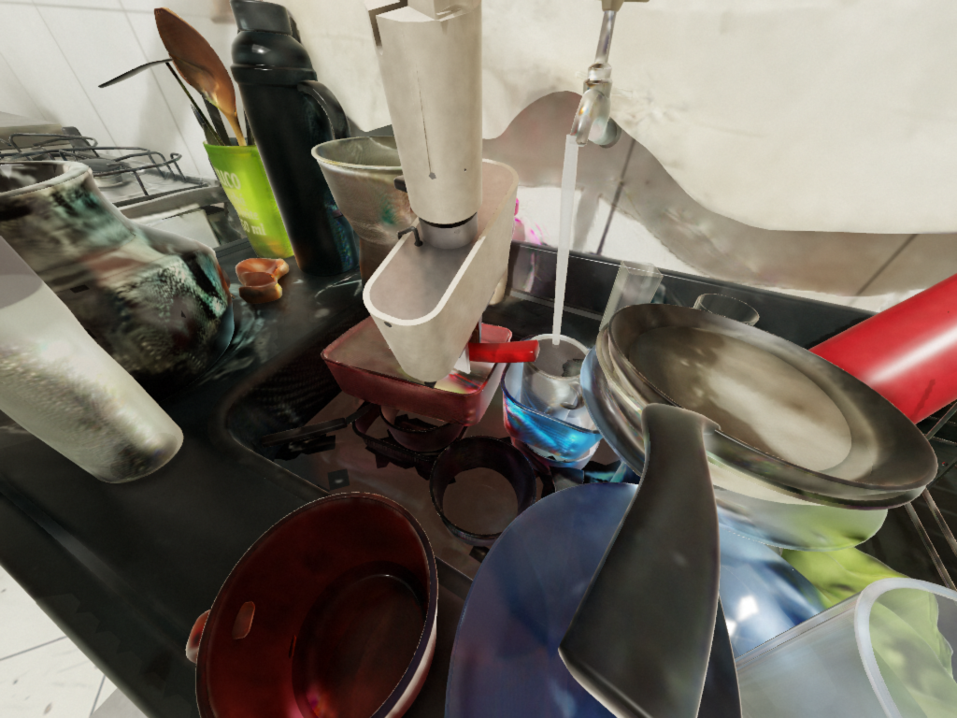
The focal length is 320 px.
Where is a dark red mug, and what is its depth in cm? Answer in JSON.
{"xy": [360, 586], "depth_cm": 21.8}
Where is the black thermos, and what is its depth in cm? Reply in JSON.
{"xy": [290, 93], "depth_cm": 39.1}
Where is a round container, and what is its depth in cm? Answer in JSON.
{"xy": [433, 441], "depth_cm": 39.2}
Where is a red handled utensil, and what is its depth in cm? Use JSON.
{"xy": [511, 351], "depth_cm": 29.6}
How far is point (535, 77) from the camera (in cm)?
30.7
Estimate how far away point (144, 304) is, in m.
0.29
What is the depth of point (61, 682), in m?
0.72
